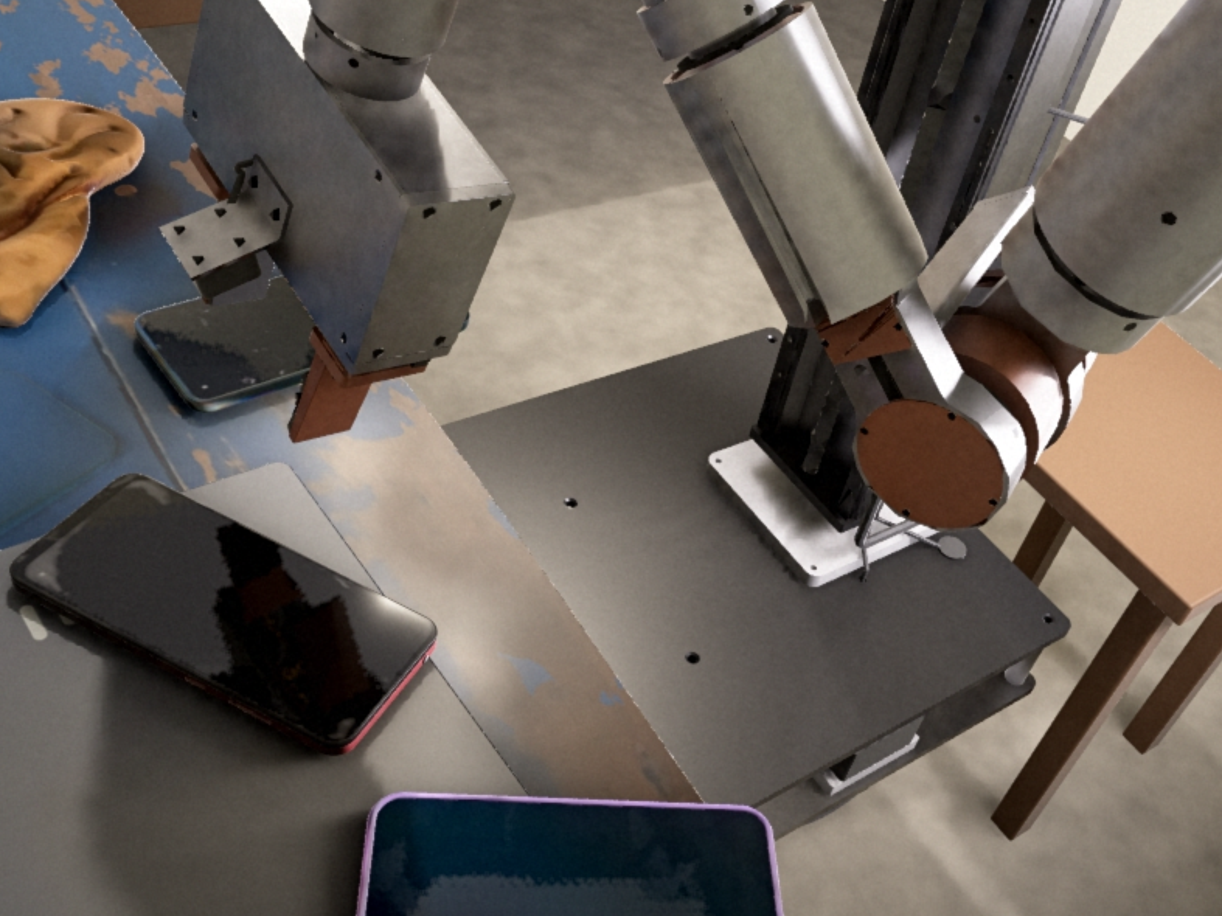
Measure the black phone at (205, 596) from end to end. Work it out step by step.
Actual size ≈ 16.7 cm
Endpoints: (62, 520), (395, 696)
Size in the image = √((395 - 62)² + (696 - 520)²) = 377 px
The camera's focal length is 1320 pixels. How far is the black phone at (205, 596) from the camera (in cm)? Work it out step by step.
Distance from the camera = focal length · actual size / size in the image = 1320 · 16.7 / 377 = 58.5 cm
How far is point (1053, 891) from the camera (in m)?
1.467
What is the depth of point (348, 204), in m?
0.457
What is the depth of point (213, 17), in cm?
49.4
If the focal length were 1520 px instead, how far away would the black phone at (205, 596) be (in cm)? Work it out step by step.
Distance from the camera = focal length · actual size / size in the image = 1520 · 16.7 / 377 = 67.3 cm
